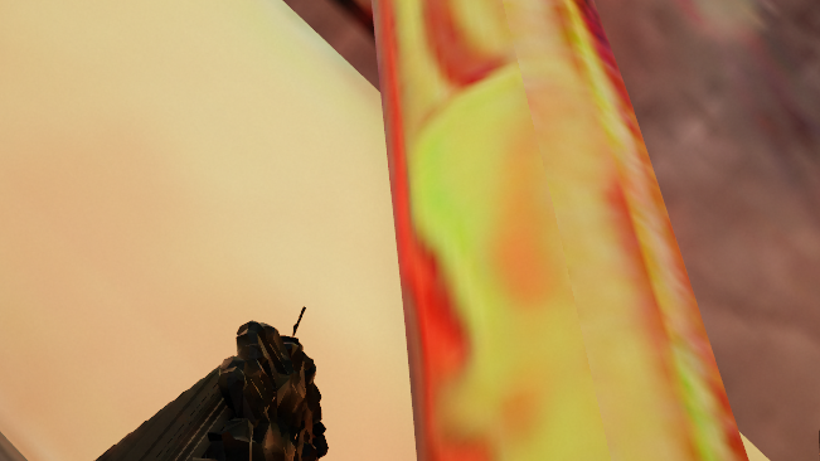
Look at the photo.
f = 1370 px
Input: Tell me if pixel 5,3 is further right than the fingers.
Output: nope
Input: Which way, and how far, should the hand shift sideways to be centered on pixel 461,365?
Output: left by 0.8 cm
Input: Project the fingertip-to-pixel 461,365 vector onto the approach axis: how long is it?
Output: around 1.1 cm
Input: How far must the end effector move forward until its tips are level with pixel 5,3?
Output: around 6.4 cm
